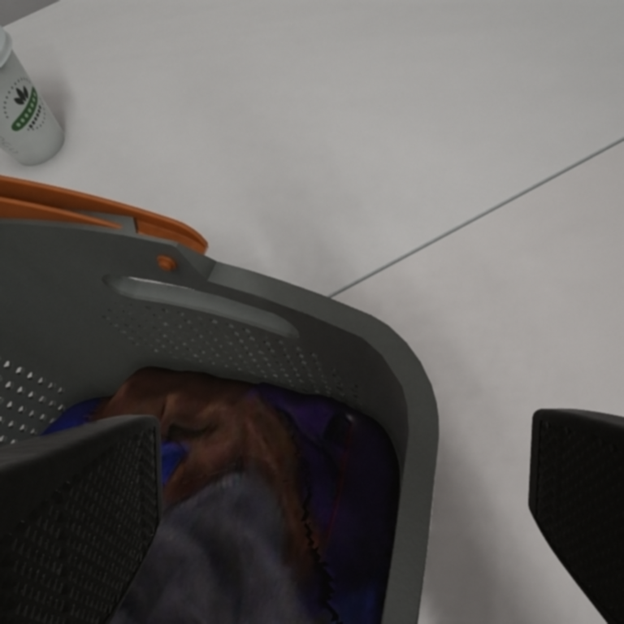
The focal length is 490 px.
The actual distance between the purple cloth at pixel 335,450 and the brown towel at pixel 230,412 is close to 0.068 m.
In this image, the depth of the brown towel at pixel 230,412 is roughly 0.300 m.
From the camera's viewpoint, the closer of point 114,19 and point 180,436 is point 180,436.
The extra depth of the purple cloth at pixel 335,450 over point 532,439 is 0.194 m.
